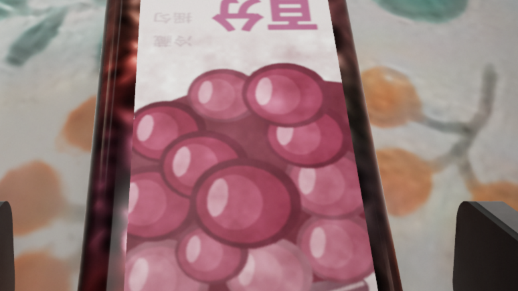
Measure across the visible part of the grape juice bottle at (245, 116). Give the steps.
Physical size ≈ 5.3 cm
Opposite edges: (94, 116), (368, 116)
Size in the image = 368 − 94 = 274 px
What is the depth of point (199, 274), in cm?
10.4
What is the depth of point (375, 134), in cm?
18.6
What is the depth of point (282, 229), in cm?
10.9
